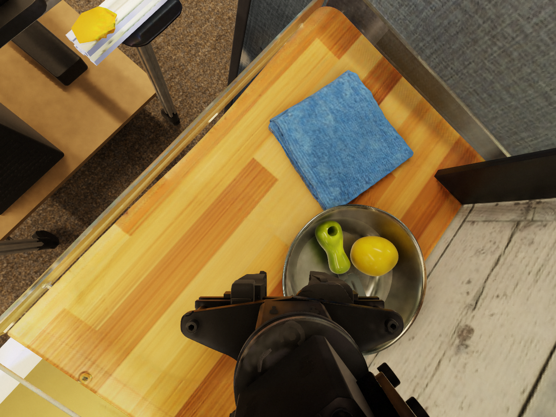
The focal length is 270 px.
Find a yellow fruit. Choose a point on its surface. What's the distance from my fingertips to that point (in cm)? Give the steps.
Where the fingertips would meet: pixel (288, 289), depth ≈ 18.6 cm
Yellow fruit: pixel (370, 258), depth ≈ 21.7 cm
Forward = object depth - fingertip depth = 21.7 - 18.6 = 3.1 cm
Right of the fingertips ≈ 6.8 cm
Down from the fingertips ≈ -1.6 cm
Distance = √(forward² + right² + down²) = √(3.1² + 6.8² + (-1.6)²) = 7.6 cm
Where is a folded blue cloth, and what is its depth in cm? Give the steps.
Position in the image: (337, 120)
Edges: (308, 96), (371, 185)
Size in pixels = √((371 - 308)² + (185 - 96)²) = 109 px
Physical size ≈ 10.2 cm
Distance from the camera = focal length × physical size / size in pixels = 270 × 10.2 / 109 = 25.3 cm
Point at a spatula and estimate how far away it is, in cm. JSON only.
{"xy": [340, 257], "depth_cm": 22.0}
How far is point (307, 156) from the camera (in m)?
0.24
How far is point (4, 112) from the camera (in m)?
0.45
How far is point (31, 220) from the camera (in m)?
0.65
